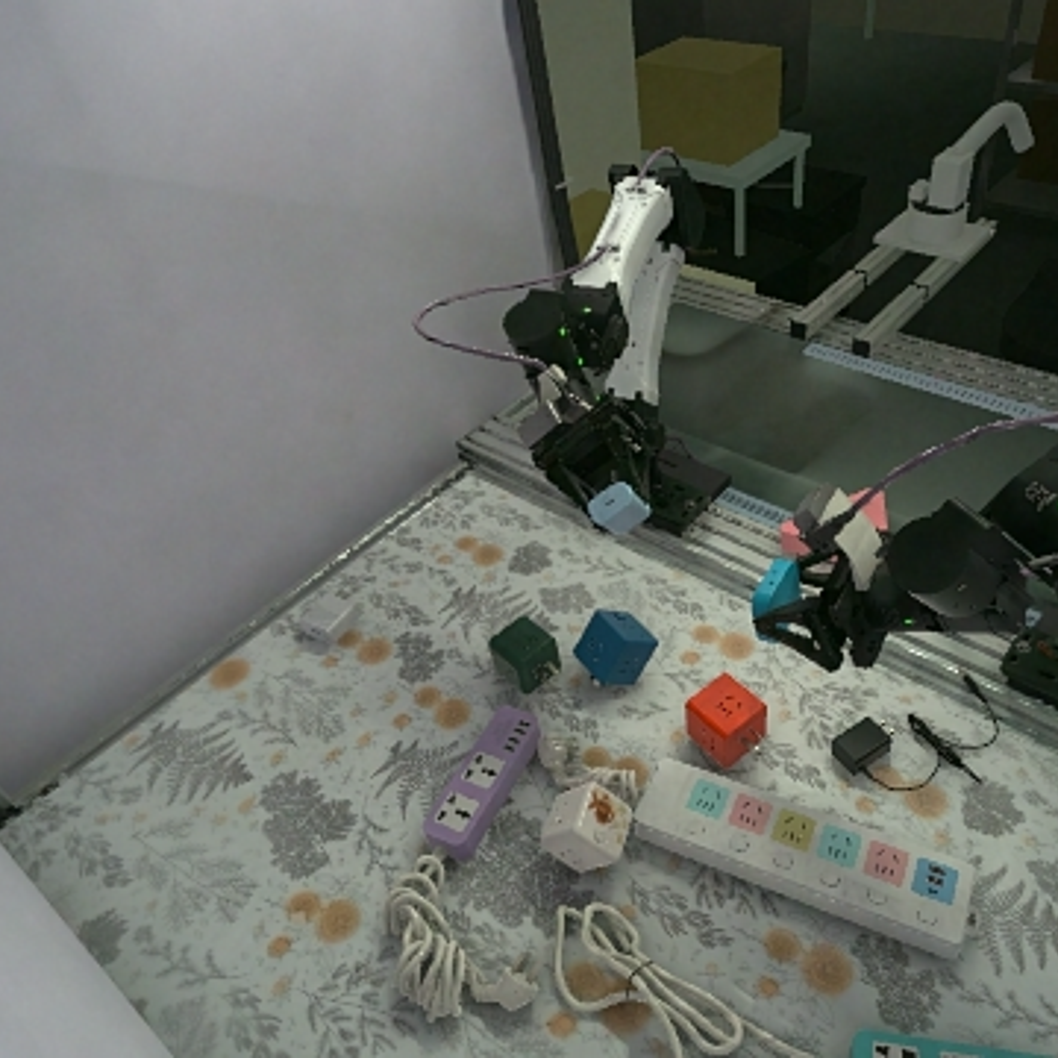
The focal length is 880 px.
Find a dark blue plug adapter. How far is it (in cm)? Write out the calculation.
Pixel: (621, 659)
Opposite edges: (594, 684), (632, 617)
Span in pixels = sqrt((632 - 594)^2 + (684 - 617)^2) = 77 px
Physical span ≈ 8.8 cm
Distance = focal length * physical span / span in pixels = 880 * 8.8 / 77 = 100.6 cm
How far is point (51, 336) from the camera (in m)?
0.854
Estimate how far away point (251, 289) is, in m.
0.998
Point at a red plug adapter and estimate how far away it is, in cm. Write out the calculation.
Pixel: (718, 715)
Opposite edges: (697, 693), (754, 746)
Span in pixels = sqrt((754 - 697)^2 + (746 - 693)^2) = 78 px
Physical span ≈ 7.6 cm
Distance = focal length * physical span / span in pixels = 880 * 7.6 / 78 = 85.7 cm
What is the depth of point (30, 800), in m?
0.962
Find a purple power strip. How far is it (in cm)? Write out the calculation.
Pixel: (451, 830)
Opposite edges: (436, 857), (527, 711)
Span in pixels = sqrt((527 - 436)^2 + (857 - 711)^2) = 172 px
Physical span ≈ 17.0 cm
Distance = focal length * physical span / span in pixels = 880 * 17.0 / 172 = 87.0 cm
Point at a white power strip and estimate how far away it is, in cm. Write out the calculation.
Pixel: (915, 886)
Opposite edges: (793, 898), (826, 814)
Span in pixels = sqrt((826 - 793)^2 + (898 - 814)^2) = 90 px
Physical span ≈ 8.1 cm
Distance = focal length * physical span / span in pixels = 880 * 8.1 / 90 = 79.2 cm
